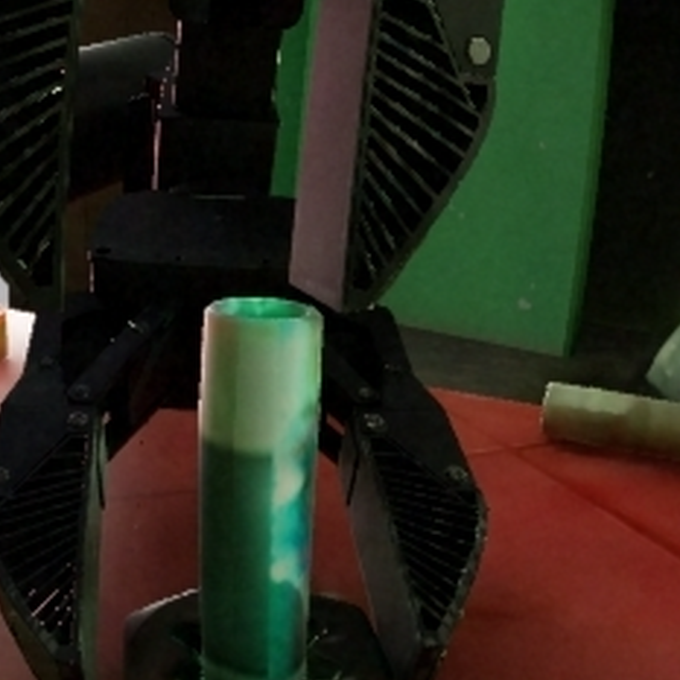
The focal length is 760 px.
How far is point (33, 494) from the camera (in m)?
0.14
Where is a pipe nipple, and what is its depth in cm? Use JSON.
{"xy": [255, 617], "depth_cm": 12.7}
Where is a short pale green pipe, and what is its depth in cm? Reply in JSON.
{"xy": [646, 427], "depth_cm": 32.1}
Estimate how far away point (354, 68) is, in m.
0.12
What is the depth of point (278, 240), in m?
0.22
